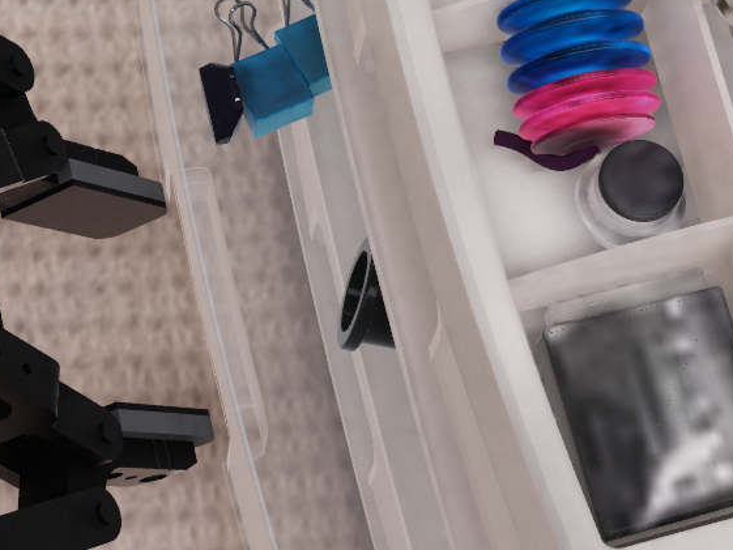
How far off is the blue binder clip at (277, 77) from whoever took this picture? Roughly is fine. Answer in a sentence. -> The camera depth at the blue binder clip at (277, 77) is 58 cm.
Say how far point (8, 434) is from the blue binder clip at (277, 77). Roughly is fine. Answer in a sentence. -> Taking depth into account, point (8, 434) and the blue binder clip at (277, 77) are 15 cm apart.
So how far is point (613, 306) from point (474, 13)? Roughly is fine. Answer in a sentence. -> Measured point to point, point (613, 306) and point (474, 13) are 7 cm apart.
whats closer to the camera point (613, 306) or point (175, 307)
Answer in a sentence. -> Looking at point (613, 306) and point (175, 307), what sits nearer the lens is point (613, 306).
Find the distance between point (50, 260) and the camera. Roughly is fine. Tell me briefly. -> The distance between the lens and point (50, 260) is 64 cm.
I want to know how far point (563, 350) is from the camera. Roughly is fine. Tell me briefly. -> Point (563, 350) has a depth from the camera of 44 cm.
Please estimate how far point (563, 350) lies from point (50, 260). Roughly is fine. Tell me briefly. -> Point (563, 350) and point (50, 260) sit about 24 cm from each other.
